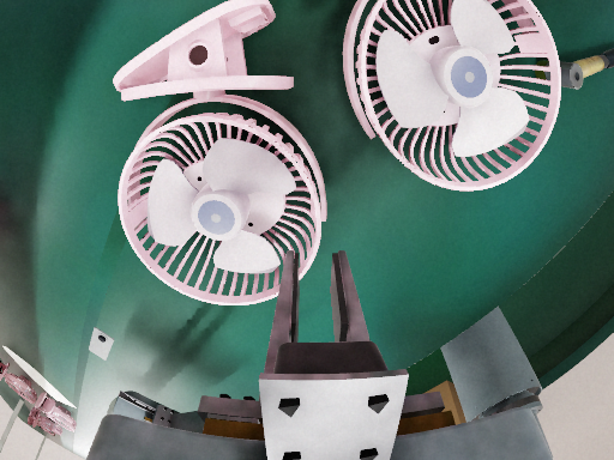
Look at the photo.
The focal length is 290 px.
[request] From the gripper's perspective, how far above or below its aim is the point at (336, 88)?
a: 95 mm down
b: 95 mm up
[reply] b
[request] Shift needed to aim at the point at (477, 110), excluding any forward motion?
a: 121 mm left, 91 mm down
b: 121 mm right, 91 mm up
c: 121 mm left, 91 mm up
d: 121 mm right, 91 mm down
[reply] b
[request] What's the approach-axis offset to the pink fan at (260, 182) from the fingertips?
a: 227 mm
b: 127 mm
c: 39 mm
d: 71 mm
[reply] d
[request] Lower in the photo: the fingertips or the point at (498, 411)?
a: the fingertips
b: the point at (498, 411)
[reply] b
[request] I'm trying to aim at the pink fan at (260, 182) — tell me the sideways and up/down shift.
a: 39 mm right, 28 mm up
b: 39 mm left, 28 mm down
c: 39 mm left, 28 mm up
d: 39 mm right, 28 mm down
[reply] c
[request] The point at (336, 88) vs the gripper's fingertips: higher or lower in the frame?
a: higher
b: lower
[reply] a
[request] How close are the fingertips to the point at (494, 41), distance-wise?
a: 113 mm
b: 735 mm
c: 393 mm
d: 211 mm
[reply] d
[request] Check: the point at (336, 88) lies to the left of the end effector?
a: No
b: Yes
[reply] a
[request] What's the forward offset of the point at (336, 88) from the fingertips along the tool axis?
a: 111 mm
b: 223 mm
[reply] a
